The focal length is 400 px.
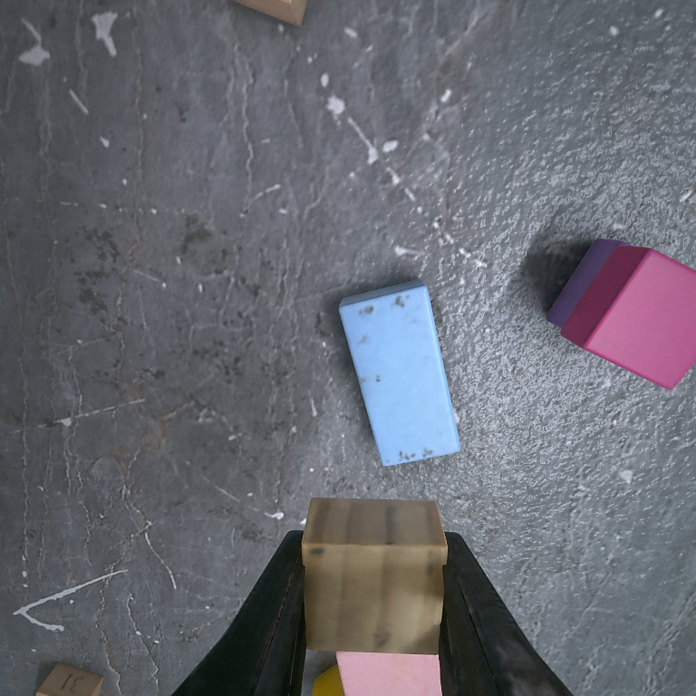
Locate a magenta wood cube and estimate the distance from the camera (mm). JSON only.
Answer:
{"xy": [623, 322], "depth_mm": 108}

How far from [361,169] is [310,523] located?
0.345ft

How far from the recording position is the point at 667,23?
113 millimetres

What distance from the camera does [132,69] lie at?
12.5cm

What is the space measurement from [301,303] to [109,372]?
8.1cm

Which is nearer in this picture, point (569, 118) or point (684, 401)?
point (569, 118)

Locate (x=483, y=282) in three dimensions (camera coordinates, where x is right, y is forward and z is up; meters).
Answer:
(0.046, 0.137, 0.022)

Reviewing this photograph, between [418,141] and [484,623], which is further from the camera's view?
[418,141]

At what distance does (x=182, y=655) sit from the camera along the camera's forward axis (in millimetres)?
201

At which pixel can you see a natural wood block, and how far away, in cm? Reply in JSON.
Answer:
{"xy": [393, 604], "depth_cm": 8.4}

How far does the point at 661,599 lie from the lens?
17.3 centimetres

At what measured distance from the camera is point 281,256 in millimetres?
139

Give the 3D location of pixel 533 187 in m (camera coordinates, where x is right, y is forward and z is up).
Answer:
(0.059, 0.128, 0.051)

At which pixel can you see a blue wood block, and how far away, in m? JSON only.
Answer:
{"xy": [408, 413], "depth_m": 0.137}

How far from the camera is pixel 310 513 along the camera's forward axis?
0.088 meters

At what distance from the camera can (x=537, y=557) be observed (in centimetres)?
17.0

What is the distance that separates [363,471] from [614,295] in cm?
10.7

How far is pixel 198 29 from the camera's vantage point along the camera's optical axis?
120mm

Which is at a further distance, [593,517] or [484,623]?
[593,517]

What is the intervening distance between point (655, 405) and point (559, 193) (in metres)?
0.086
